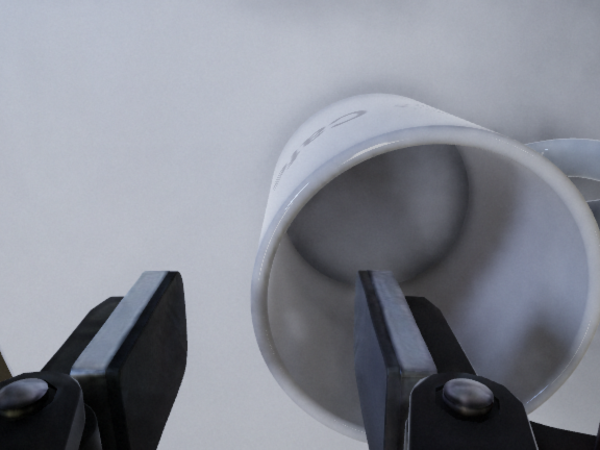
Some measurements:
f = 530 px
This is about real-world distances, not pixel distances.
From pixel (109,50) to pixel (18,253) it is 9.3 centimeters.
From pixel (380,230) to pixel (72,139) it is 12.6 centimeters.
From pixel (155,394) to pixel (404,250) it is 14.7 centimeters.
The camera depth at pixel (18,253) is 22.0 centimeters.
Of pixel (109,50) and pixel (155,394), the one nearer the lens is pixel (155,394).
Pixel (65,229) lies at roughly 21.7 centimeters from the camera.
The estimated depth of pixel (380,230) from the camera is 21.1 centimeters.
